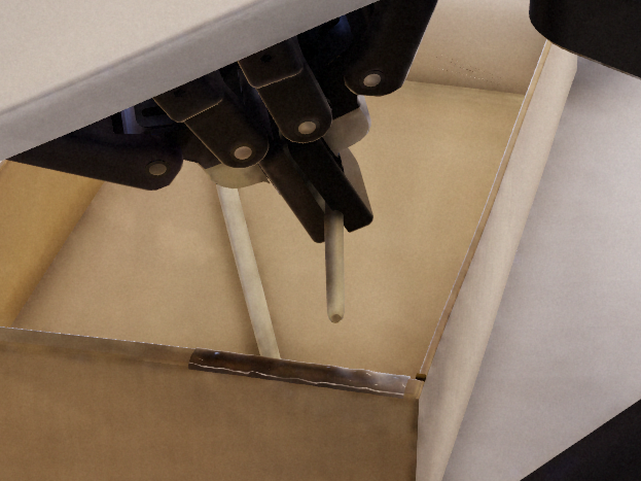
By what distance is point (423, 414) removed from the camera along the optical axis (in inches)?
21.40

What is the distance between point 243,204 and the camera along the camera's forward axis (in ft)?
2.28

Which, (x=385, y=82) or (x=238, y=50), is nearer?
(x=238, y=50)

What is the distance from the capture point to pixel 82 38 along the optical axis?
415 mm

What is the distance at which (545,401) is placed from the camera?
0.62 m

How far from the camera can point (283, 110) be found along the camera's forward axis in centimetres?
56.2

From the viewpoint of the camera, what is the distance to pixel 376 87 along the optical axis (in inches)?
22.05

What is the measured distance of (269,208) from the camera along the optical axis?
694mm

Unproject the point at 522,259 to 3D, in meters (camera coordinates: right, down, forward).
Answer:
(0.053, 0.005, 0.677)

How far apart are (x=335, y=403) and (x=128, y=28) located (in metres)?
0.15

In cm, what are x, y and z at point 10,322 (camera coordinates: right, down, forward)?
(-7.7, 2.1, 63.8)

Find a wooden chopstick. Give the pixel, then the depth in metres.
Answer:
(254, 299), 0.641 metres

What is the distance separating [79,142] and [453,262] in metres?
0.14

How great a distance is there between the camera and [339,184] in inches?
23.14

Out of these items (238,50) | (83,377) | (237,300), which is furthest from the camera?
(237,300)

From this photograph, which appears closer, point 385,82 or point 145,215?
point 385,82

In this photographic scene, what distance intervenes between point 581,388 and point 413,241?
7.8 centimetres
